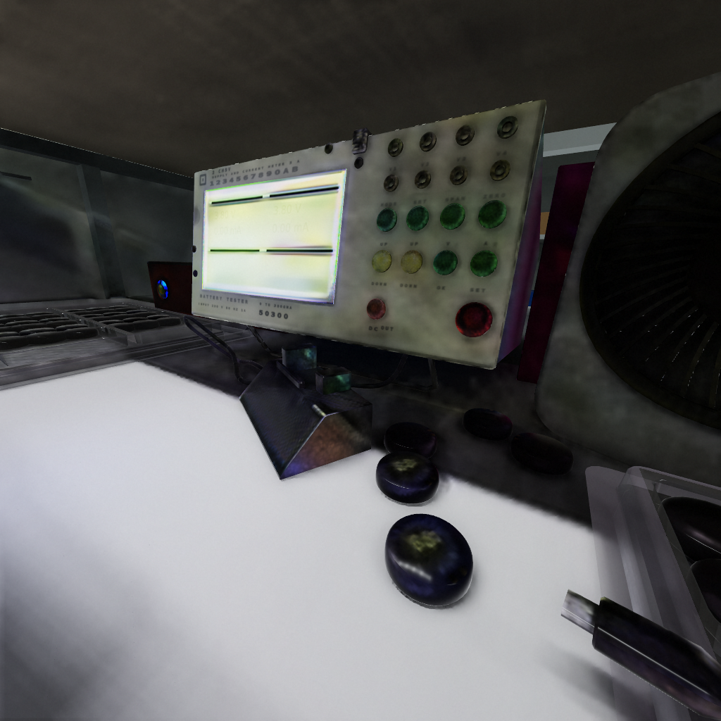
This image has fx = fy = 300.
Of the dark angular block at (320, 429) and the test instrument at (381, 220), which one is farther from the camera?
test instrument
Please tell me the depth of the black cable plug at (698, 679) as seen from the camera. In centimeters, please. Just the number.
5.7
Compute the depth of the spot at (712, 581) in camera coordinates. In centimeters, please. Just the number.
8.2
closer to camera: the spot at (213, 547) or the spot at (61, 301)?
spot at (213, 547)
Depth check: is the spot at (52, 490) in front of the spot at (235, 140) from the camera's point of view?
Yes.
